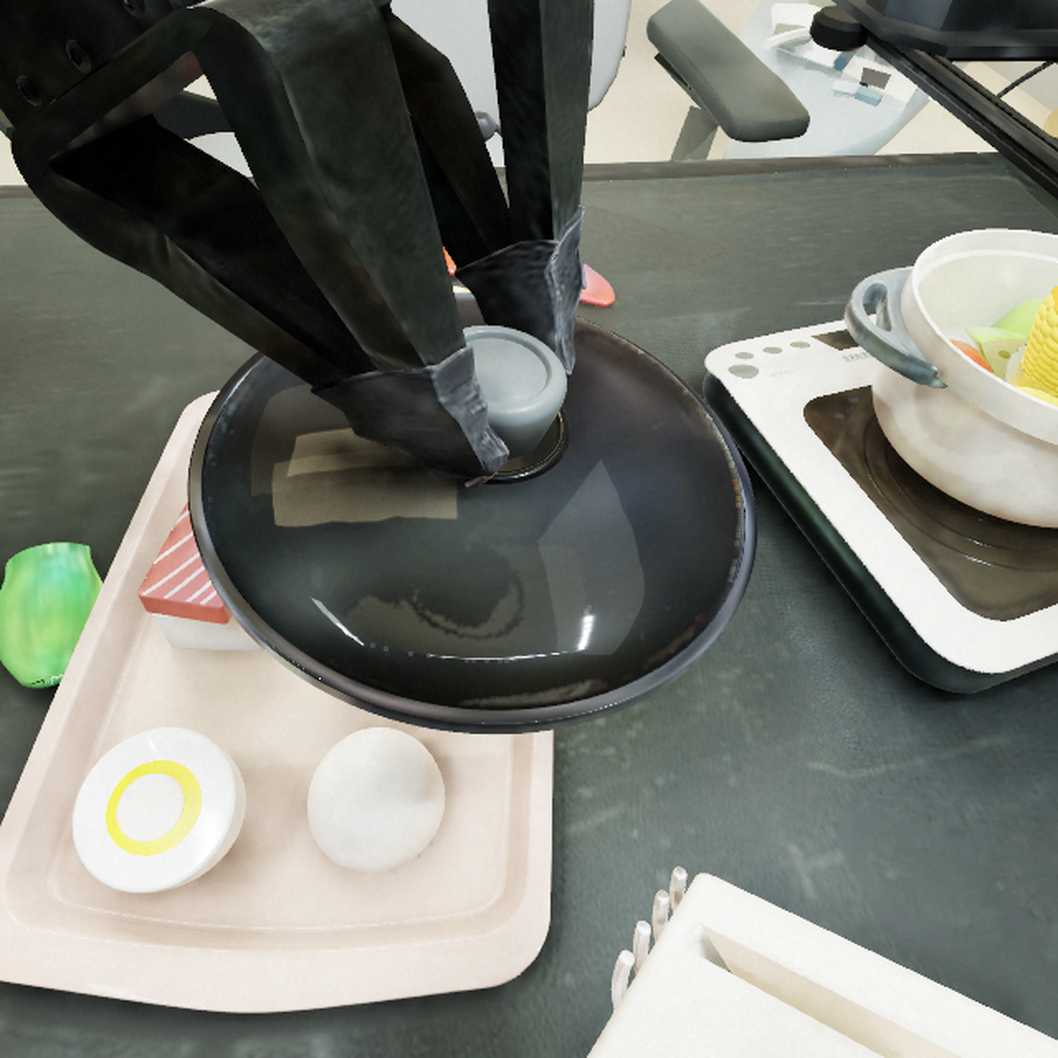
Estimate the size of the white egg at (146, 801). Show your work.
True size: about 4.1 cm
Edge pixels: (102, 757), (213, 867)
Size in the image = sqrt((213 - 102)^2 + (867 - 757)^2) = 156 px
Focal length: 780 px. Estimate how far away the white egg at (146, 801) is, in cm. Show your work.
Distance = focal length * true size / size in the image = 780 * 4.1 / 156 = 20.5 cm
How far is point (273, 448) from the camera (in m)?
0.15
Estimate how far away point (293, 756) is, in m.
0.24
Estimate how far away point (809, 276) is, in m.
0.44
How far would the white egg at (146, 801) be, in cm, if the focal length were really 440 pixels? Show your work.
Distance = focal length * true size / size in the image = 440 * 4.1 / 156 = 11.6 cm
